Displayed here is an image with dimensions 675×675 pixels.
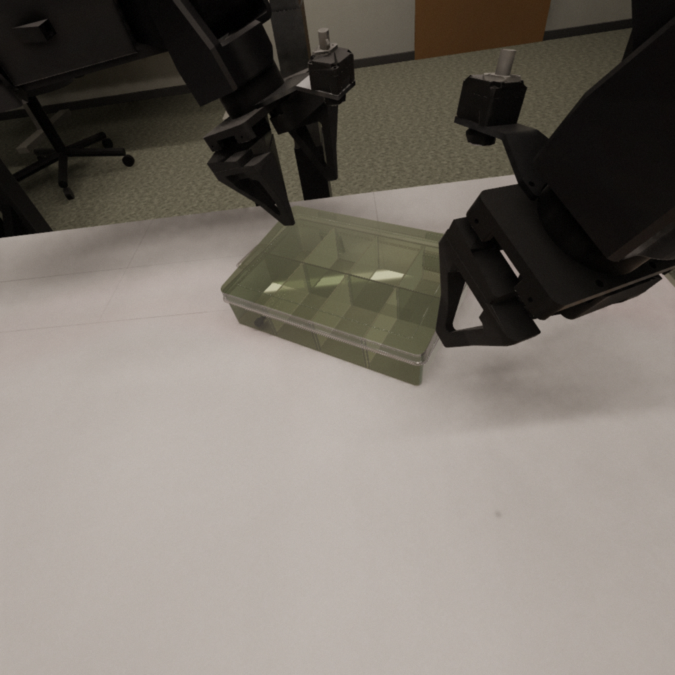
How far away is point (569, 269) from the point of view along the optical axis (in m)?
0.183

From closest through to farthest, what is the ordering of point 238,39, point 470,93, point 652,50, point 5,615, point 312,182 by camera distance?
point 652,50, point 470,93, point 5,615, point 238,39, point 312,182

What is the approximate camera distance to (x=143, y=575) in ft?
0.858

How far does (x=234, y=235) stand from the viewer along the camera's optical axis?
514 millimetres

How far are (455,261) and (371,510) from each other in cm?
16.8

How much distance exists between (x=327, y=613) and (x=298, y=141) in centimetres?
41.0

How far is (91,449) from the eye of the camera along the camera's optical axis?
0.329 meters

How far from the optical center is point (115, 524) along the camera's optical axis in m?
0.286

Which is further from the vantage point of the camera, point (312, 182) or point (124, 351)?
point (312, 182)

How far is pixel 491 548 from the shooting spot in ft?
0.816

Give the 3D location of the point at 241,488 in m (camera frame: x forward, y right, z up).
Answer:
(0.292, -0.068, -0.107)

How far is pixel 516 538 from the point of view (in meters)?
0.251

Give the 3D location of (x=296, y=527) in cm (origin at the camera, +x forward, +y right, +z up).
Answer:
(27.0, -2.7, -12.4)

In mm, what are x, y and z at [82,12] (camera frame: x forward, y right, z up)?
(313, -193, 245)

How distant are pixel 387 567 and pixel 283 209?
0.996 feet

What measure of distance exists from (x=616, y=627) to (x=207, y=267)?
0.454 m

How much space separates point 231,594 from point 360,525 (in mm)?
87

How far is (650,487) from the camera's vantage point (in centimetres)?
26.1

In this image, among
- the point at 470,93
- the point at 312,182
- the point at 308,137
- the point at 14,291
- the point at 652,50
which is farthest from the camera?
the point at 312,182

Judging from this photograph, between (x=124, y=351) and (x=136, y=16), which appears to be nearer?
(x=136, y=16)

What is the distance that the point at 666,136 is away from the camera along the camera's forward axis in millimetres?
133

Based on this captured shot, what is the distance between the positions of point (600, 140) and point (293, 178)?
6.268 feet

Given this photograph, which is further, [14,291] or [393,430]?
[14,291]
